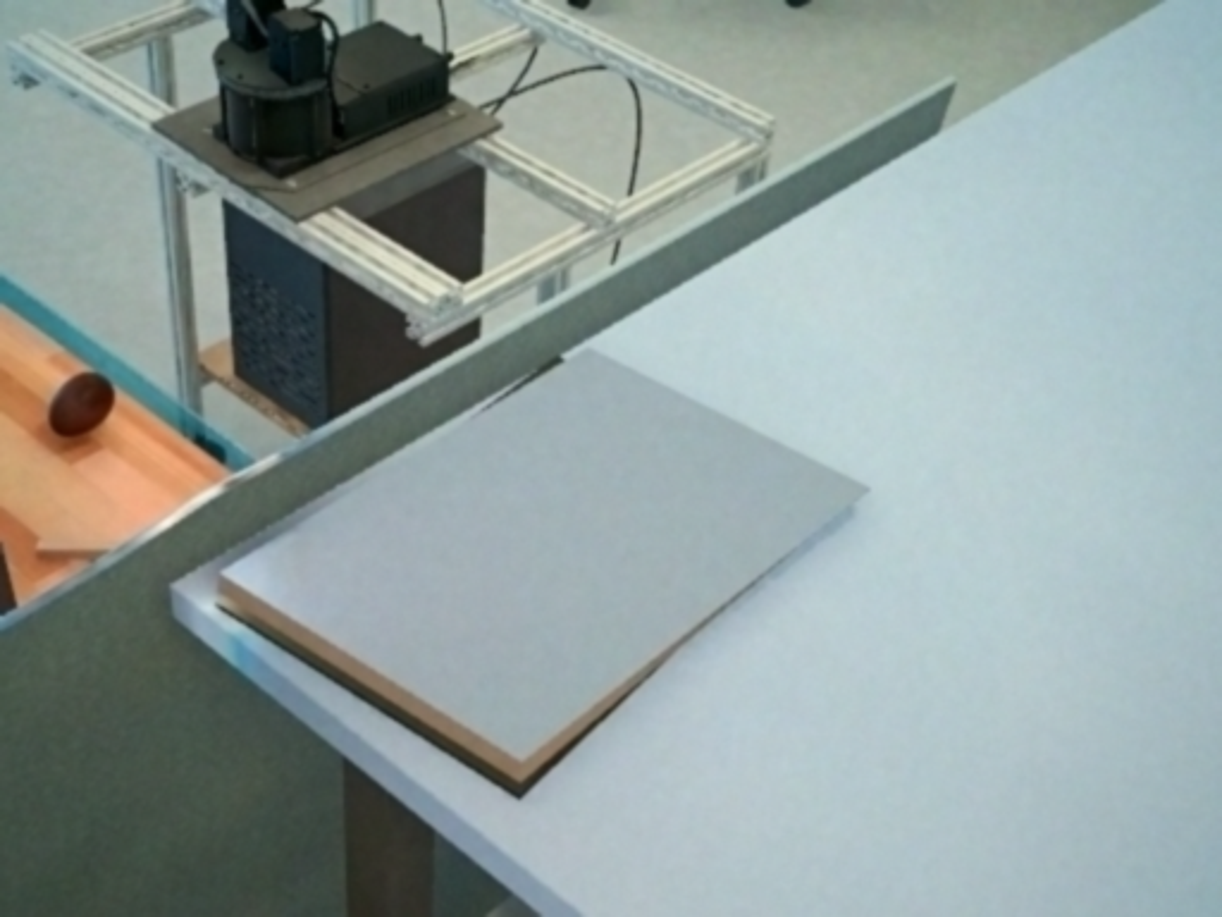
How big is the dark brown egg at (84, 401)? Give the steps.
Physical size ≈ 5.4 cm
Edges: (54, 432), (107, 379)
Size in pixels = √((107 - 54)² + (432 - 379)²) = 75 px
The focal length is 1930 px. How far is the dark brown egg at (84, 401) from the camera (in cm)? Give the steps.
Distance from the camera = focal length × physical size / size in pixels = 1930 × 5.4 / 75 = 139.0 cm
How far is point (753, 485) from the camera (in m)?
1.13
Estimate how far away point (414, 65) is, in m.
1.61
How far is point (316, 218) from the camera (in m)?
1.53
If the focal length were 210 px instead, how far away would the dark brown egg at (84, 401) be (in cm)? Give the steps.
Distance from the camera = focal length × physical size / size in pixels = 210 × 5.4 / 75 = 15.1 cm
